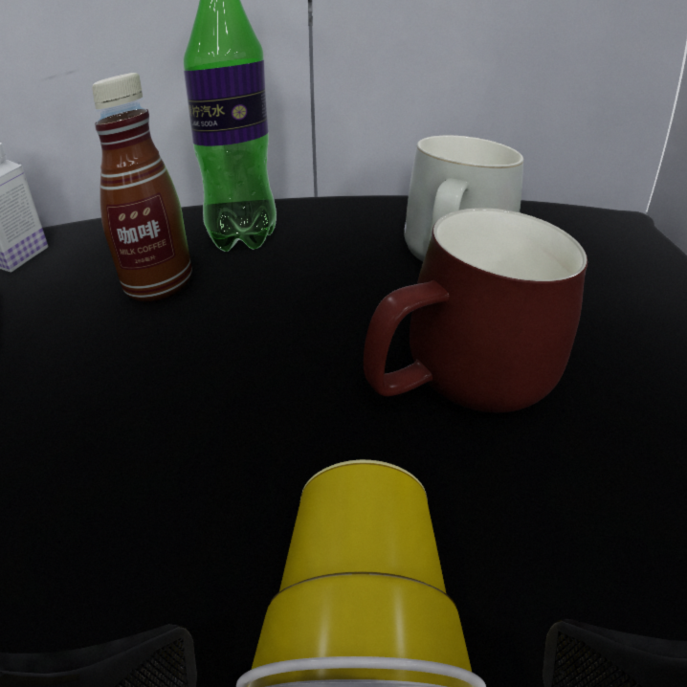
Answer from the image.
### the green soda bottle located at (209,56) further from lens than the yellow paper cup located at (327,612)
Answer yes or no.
yes

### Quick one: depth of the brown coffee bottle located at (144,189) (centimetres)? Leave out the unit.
28.6

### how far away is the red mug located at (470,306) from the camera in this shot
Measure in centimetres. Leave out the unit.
20.8

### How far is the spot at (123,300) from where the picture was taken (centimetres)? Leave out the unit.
34.5

